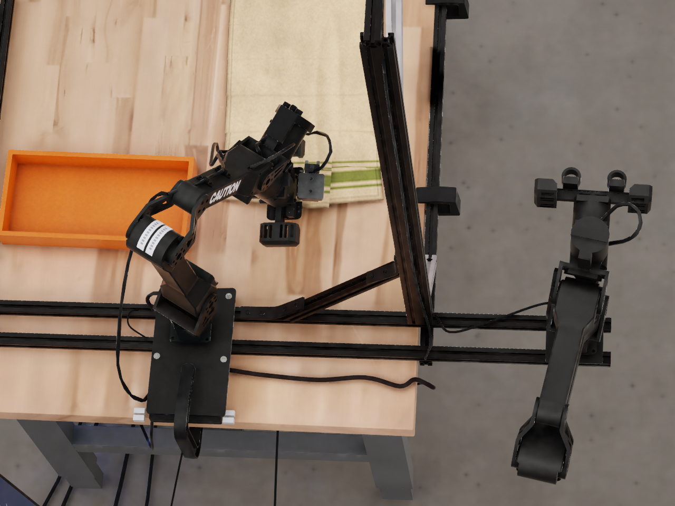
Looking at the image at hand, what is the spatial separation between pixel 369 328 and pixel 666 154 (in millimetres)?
1185

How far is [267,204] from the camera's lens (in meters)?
3.646

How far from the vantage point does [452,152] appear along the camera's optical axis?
15.320ft

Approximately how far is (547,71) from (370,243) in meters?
1.124

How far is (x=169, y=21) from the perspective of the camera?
3.892 m

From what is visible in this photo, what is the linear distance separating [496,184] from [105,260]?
1.144 m

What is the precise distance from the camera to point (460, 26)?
4768 mm

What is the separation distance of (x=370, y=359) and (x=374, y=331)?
47 mm

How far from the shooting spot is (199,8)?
12.784 ft

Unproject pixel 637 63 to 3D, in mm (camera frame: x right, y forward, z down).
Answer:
(617, 4705, -390)

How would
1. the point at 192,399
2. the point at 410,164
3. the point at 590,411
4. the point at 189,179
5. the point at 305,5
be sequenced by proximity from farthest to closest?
the point at 590,411
the point at 305,5
the point at 192,399
the point at 189,179
the point at 410,164

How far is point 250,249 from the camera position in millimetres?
3733

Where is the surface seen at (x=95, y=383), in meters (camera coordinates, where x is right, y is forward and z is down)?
(-0.389, 3.674, 0.210)

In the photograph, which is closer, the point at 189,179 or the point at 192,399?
the point at 189,179

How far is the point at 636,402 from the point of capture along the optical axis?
14.604ft

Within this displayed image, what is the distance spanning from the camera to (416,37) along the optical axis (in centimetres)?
384.3

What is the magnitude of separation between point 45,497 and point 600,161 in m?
1.301

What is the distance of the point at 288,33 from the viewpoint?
3.860 meters

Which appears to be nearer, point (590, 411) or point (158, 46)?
point (158, 46)

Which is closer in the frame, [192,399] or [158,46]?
[192,399]

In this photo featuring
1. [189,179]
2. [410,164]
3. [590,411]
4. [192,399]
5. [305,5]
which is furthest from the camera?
[590,411]

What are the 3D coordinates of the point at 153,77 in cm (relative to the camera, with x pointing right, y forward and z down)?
(-31.1, 385.8, -29.6)

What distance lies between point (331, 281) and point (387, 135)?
2.669ft
